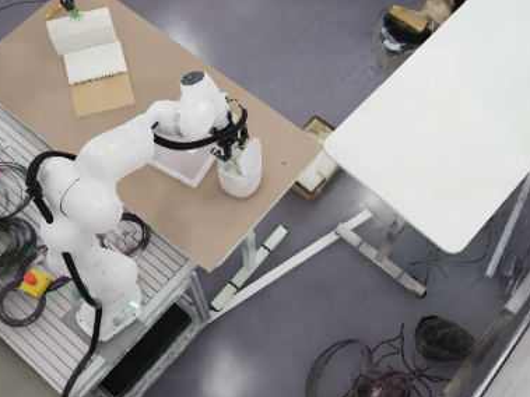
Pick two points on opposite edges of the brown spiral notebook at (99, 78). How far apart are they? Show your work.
Real size ≈ 20.8 cm
Opposite edges: (70, 85), (127, 72)
Size in the image = sqrt((127 - 70)^2 + (85 - 72)^2) = 58 px
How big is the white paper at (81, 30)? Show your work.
Real size ≈ 21.1 cm
Opposite edges: (50, 38), (111, 23)
Size in the image = sqrt((111 - 50)^2 + (38 - 23)^2) = 63 px
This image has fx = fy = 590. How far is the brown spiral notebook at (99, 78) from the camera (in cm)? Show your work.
Depth = focal length * real size / size in the image = 590 * 20.8 / 58 = 211.6 cm
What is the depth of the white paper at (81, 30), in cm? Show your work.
Depth = focal length * real size / size in the image = 590 * 21.1 / 63 = 197.6 cm
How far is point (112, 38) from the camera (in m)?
2.067
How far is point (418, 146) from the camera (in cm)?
206.0
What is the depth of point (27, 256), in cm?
203.2
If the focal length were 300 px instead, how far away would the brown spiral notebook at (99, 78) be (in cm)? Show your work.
Depth = focal length * real size / size in the image = 300 * 20.8 / 58 = 107.6 cm
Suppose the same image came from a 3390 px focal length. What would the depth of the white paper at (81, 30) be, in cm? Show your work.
Depth = focal length * real size / size in the image = 3390 * 21.1 / 63 = 1135.4 cm
